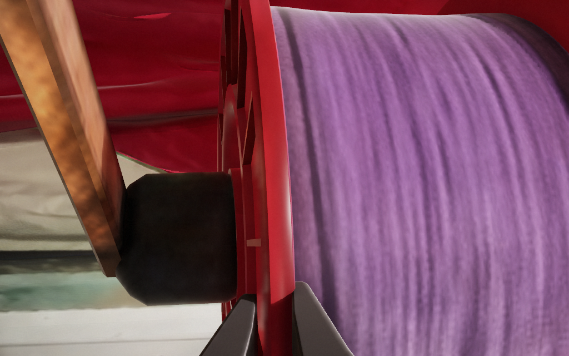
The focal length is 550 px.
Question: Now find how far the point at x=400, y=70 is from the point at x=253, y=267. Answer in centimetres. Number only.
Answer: 6.6

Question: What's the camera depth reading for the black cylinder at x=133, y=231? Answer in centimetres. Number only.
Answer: 17.8

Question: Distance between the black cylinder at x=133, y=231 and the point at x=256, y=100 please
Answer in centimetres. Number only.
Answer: 8.3

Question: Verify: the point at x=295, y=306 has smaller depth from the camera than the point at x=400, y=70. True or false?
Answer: true

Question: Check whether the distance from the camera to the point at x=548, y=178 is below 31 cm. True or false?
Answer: true

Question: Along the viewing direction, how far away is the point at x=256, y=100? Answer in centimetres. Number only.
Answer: 11.6

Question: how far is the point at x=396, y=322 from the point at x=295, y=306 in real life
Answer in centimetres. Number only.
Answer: 3.8

